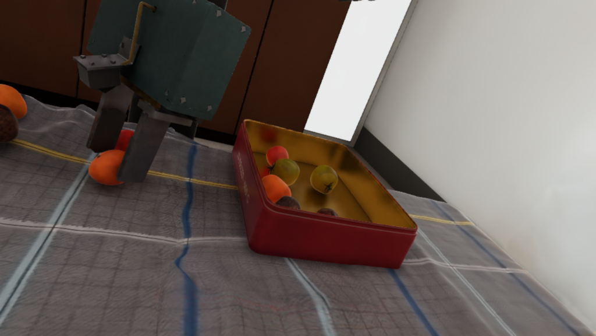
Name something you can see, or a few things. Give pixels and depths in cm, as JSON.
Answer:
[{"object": "green tomato", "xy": [321, 174], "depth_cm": 45.6}]

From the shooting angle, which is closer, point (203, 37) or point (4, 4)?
point (203, 37)

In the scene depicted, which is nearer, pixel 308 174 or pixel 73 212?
pixel 73 212

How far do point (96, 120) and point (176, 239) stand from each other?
141 millimetres

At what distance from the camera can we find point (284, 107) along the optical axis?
2114mm

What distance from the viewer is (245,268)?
29.3 cm

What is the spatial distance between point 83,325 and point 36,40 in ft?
6.484

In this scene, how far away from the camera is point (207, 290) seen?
255 mm

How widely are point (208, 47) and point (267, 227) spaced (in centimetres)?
15.8

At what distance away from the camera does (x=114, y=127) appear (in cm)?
33.6

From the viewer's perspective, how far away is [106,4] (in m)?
0.311

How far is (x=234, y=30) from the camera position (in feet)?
0.853

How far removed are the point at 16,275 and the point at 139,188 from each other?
139 millimetres

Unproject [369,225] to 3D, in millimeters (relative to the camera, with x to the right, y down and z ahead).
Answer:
(71, 57, 333)

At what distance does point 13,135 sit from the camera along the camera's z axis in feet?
1.012

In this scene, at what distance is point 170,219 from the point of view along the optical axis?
318mm

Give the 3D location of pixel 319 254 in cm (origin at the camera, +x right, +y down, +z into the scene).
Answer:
(2.2, 8.5, 33.3)

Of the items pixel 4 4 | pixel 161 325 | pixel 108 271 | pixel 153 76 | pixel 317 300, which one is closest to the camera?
pixel 161 325
